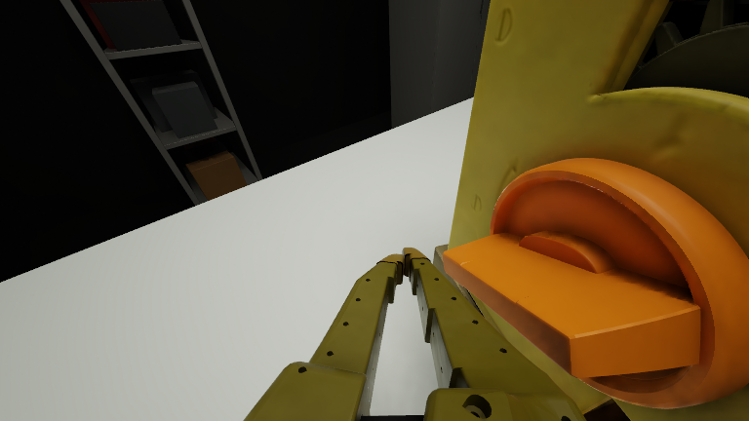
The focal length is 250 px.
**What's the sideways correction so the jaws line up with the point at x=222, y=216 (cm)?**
26.7 left

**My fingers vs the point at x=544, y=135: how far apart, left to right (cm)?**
7.4 right

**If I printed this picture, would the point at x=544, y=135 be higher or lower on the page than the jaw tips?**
higher

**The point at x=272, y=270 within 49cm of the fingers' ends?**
yes

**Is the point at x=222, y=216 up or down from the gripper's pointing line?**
down

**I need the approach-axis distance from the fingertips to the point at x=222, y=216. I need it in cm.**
28.7

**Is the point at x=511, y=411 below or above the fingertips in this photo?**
below

